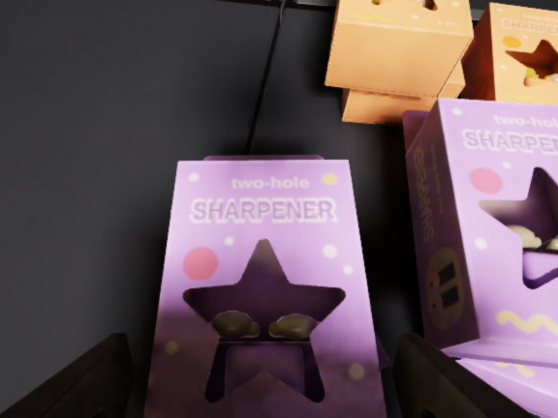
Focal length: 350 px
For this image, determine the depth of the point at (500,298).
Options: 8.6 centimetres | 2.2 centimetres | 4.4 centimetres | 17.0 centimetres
8.6 centimetres
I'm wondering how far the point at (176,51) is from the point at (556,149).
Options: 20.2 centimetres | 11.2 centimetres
20.2 centimetres
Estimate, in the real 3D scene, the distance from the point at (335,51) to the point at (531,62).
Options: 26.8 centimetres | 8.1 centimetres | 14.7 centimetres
14.7 centimetres
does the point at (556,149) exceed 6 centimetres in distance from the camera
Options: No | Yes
Yes
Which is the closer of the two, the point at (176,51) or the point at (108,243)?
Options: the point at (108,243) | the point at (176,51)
the point at (108,243)
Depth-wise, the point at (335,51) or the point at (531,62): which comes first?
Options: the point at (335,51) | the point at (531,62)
the point at (335,51)
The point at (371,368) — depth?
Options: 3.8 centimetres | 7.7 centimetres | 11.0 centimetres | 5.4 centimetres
7.7 centimetres
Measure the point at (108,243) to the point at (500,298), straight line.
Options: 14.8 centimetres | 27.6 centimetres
14.8 centimetres
